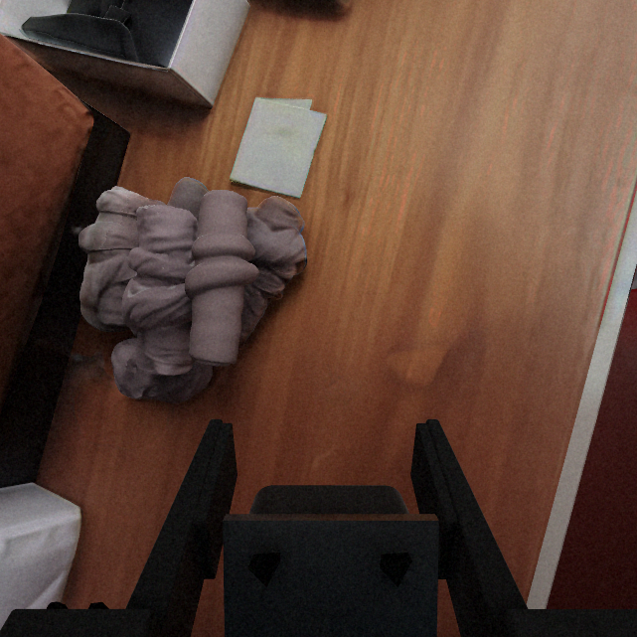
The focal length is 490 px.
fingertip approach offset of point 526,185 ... 20 centimeters
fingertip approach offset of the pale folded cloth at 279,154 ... 28 centimeters
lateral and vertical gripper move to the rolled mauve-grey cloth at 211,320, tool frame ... 7 centimeters left, 2 centimeters down
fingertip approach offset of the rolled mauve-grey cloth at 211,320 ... 15 centimeters
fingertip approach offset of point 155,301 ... 17 centimeters
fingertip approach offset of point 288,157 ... 27 centimeters
